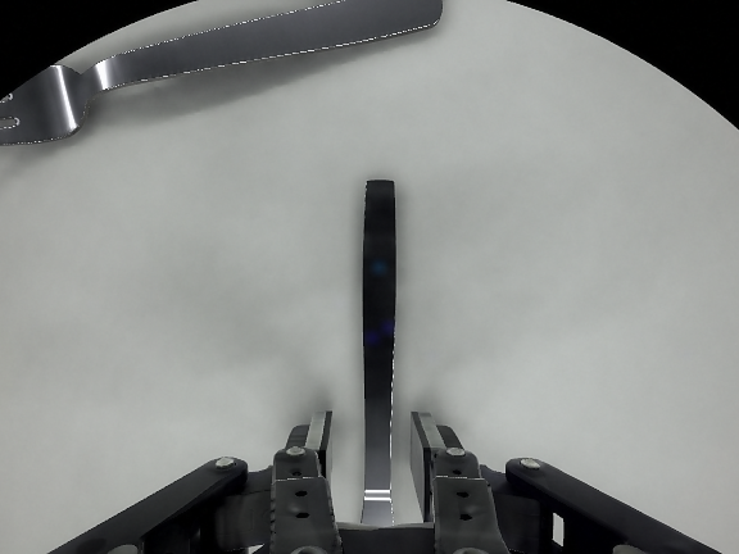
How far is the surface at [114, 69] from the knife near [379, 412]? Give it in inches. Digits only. 5.8
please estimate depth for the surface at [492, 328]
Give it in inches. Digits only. 7.0
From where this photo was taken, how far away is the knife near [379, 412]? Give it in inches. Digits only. 6.9
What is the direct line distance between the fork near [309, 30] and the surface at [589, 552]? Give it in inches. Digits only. 6.7
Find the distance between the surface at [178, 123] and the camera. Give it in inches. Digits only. 6.8
